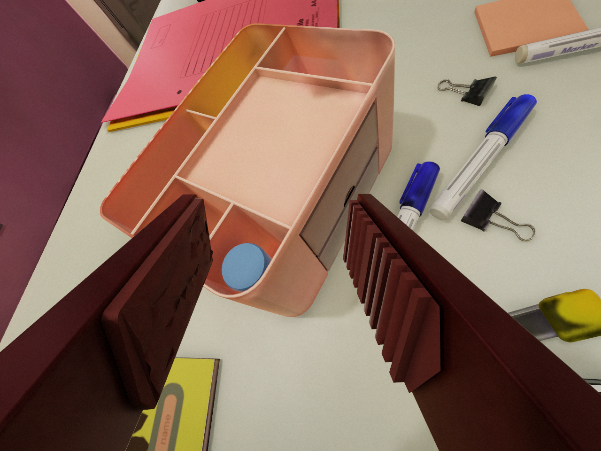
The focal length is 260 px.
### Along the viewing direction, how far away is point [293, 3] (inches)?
14.4

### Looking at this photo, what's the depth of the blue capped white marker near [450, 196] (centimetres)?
19.4

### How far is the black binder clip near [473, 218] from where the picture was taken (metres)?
0.191

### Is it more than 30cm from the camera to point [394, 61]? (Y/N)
N.

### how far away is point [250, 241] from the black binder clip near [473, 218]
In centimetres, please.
16.4

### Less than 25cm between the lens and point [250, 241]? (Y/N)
Y.

